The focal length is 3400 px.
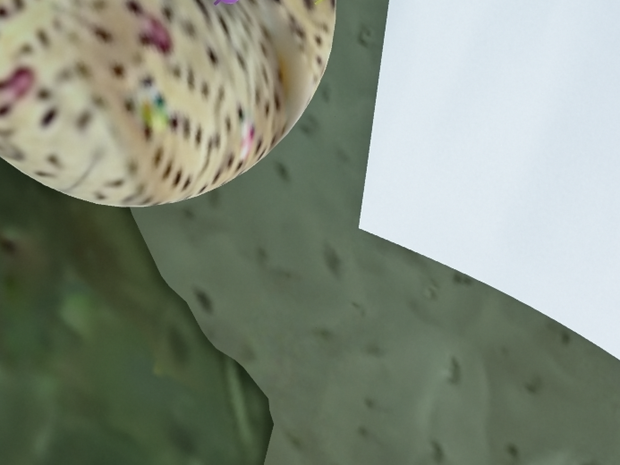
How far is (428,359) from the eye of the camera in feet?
2.034

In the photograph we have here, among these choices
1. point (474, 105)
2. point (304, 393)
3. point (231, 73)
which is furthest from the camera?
point (474, 105)

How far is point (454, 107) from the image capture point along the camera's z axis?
64.0 centimetres

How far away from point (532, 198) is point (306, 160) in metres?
0.049

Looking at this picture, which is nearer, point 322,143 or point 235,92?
point 235,92

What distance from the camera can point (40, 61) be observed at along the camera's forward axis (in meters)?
0.522

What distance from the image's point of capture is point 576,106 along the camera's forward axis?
25.85 inches

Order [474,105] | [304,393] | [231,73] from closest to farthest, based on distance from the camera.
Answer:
[231,73] < [304,393] < [474,105]

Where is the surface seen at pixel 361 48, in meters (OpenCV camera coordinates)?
(0.010, -0.034, 0.637)

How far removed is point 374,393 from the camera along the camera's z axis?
2.006 feet

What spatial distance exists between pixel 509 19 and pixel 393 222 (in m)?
0.055

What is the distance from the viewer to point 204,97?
0.533 metres

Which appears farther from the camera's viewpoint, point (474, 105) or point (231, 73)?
point (474, 105)

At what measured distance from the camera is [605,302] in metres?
0.644

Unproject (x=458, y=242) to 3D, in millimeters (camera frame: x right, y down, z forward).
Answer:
(28, 2, 630)

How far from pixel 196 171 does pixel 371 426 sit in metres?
0.090

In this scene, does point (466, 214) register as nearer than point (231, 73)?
No

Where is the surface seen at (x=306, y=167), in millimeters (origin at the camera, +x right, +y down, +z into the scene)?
(-1, -12, 620)

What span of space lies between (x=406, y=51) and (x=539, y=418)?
0.240 feet

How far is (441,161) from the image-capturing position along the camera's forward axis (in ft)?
2.081

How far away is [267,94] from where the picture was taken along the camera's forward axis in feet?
1.777

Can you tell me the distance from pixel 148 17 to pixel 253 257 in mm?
86

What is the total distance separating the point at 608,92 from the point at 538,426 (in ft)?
0.240
